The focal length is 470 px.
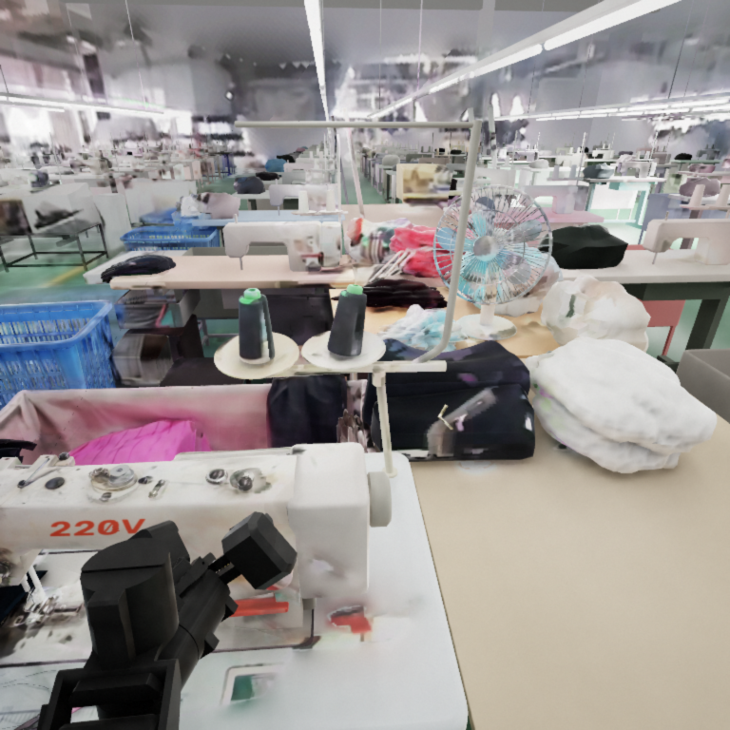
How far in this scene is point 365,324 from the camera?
69.40 inches

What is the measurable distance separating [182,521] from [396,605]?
0.33 metres

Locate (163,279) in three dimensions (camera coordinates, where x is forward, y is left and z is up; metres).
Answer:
(2.189, 0.932, 0.395)

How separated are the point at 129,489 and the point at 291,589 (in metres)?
0.24

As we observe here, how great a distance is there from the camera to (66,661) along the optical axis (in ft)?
1.99

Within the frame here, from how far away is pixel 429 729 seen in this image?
540 millimetres

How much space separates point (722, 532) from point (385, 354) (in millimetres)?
788

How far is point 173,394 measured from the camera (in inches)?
53.63

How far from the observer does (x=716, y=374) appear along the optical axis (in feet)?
4.86

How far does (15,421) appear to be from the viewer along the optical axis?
128.8 centimetres

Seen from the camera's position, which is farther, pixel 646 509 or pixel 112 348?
pixel 112 348

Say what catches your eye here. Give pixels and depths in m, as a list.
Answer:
- dark thread cone (344, 317): 0.786 m
- blue basket (66, 352): 1.626 m
- thread stand (230, 351): 0.828 m
- table fan (490, 242): 1.423 m
- red sewing machine lever (258, 607): 0.585 m

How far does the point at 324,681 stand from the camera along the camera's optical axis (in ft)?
1.92

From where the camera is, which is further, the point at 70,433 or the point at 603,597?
the point at 70,433

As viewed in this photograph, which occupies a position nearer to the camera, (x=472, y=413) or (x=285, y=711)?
(x=285, y=711)

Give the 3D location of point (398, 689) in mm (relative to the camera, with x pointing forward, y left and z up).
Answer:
(577, -41, -397)

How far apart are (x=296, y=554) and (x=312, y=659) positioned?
0.26m

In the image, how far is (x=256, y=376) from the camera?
767 mm
